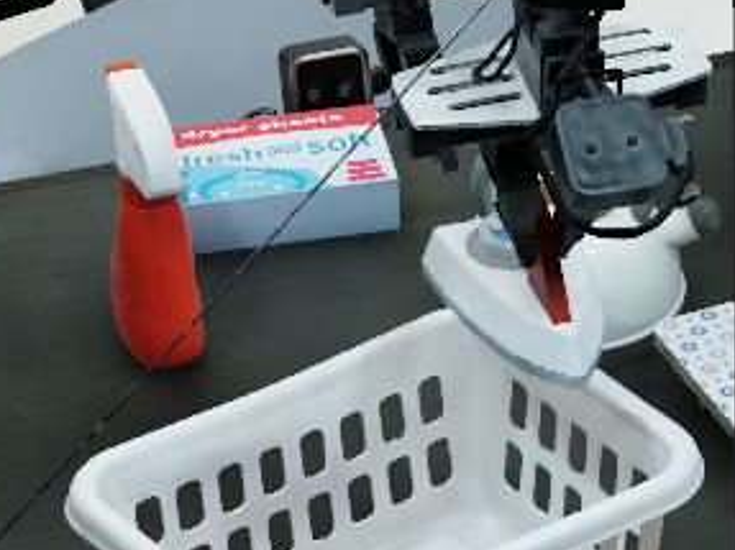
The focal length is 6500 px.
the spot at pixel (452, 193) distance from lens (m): 3.6
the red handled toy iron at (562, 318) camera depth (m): 3.2
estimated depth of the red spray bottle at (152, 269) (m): 3.4
